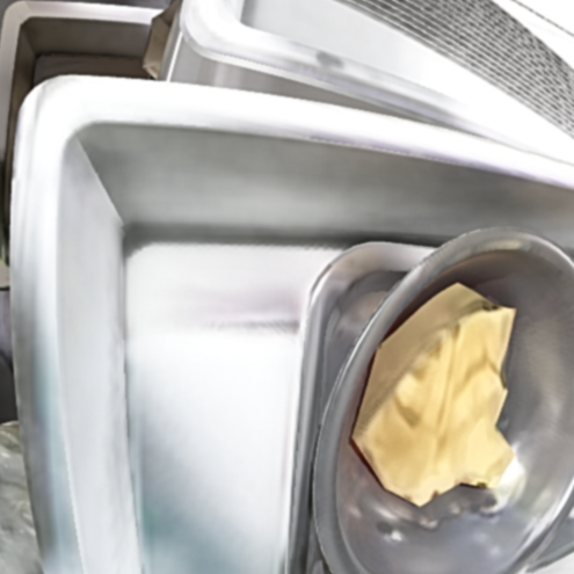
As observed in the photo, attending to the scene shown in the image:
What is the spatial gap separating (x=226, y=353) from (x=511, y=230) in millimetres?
120

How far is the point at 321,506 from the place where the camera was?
157mm

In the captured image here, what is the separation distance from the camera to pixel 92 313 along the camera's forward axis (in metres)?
0.143

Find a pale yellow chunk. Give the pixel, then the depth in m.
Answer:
(416,377), 0.207 m

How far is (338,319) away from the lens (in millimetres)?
208

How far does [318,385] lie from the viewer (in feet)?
0.620

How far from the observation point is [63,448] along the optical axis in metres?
0.117

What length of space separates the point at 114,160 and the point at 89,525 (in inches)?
4.06

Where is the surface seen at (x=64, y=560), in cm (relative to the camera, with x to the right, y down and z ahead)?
(-6.0, 7.3, 11.6)

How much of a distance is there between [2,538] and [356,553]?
293mm

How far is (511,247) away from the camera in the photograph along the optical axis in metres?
0.188

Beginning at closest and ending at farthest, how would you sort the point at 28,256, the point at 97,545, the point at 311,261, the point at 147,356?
1. the point at 28,256
2. the point at 97,545
3. the point at 147,356
4. the point at 311,261

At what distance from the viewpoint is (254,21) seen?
0.675 feet

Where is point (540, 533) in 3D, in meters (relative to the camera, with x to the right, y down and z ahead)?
(0.128, 0.124, 0.218)

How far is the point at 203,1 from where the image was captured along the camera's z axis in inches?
5.49

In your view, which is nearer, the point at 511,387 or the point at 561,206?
the point at 561,206

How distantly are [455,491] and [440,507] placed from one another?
12 millimetres

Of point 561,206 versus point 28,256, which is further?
point 561,206
